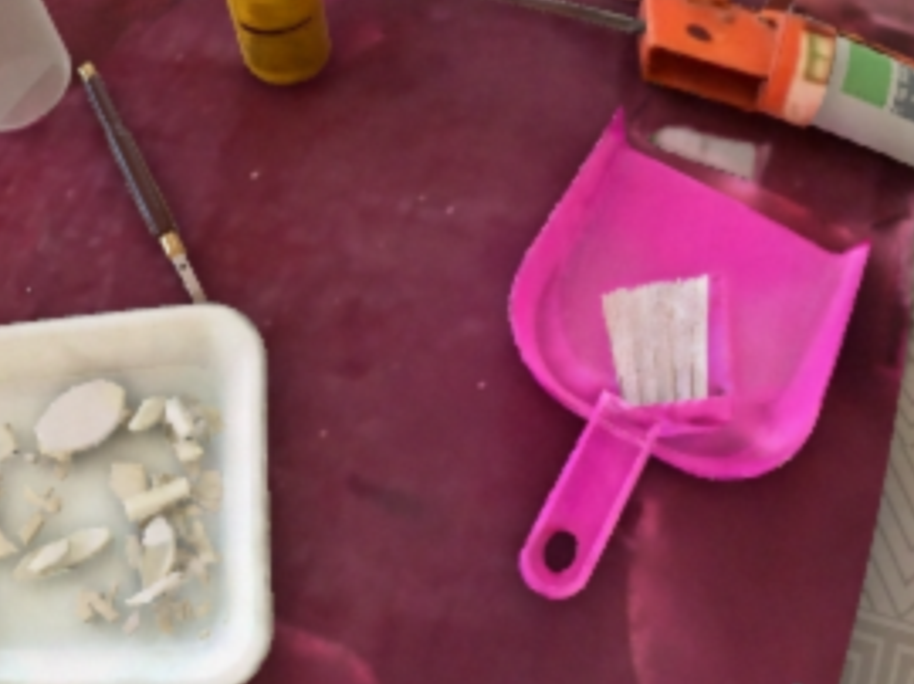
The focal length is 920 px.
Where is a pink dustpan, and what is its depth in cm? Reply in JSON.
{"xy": [770, 323], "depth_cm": 37.9}
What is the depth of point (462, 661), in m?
0.34
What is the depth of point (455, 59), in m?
0.42
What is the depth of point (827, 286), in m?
0.38
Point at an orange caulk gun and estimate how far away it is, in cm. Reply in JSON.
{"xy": [692, 52], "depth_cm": 38.8}
